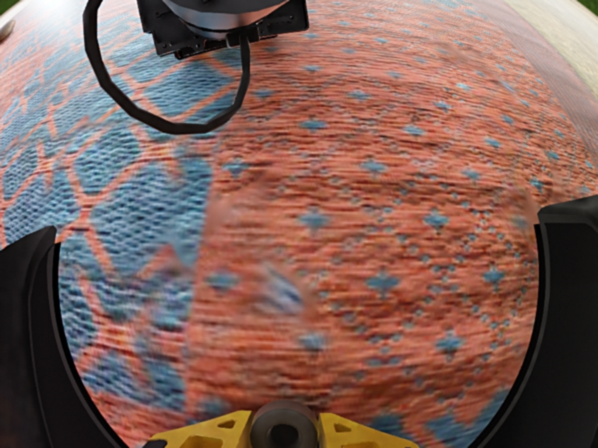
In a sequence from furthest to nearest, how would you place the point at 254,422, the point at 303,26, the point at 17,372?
the point at 303,26 → the point at 254,422 → the point at 17,372

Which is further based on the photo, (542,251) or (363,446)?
(363,446)

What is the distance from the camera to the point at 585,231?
0.45 inches

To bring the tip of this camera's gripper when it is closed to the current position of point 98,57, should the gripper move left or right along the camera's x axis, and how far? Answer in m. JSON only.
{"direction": "left", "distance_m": 0.046}

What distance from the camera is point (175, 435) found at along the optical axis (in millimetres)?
62

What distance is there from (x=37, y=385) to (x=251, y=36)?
0.147 meters

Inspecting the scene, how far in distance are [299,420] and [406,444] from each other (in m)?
0.036

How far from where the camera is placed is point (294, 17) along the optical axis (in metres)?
0.143

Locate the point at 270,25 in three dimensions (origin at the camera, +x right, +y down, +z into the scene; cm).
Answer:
(-1.8, -12.5, 14.6)

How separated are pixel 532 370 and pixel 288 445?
0.101 m

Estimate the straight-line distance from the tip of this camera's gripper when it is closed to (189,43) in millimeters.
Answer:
197

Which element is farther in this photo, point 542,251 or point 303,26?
point 303,26

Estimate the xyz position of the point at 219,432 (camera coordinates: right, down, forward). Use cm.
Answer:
(-2.4, 6.4, 6.7)

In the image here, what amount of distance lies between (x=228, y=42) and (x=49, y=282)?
14.0 centimetres

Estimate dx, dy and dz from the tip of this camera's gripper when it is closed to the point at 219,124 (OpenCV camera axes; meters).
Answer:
(-0.024, -0.109, 0.013)

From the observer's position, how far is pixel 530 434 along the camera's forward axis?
9 mm

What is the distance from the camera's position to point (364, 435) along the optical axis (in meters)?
0.066

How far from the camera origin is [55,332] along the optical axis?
0.011 metres

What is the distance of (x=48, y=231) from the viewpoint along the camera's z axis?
0.038 ft

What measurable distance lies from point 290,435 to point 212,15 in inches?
5.43

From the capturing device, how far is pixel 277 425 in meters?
0.083

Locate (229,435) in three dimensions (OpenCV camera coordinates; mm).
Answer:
(-21, 64, 66)

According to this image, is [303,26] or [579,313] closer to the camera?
[579,313]

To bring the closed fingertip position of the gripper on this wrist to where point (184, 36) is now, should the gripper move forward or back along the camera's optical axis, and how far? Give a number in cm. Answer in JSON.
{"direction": "forward", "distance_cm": 4.9}

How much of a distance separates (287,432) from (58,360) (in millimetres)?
99

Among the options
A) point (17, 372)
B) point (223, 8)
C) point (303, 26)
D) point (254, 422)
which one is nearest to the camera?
point (17, 372)

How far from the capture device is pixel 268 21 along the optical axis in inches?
5.55
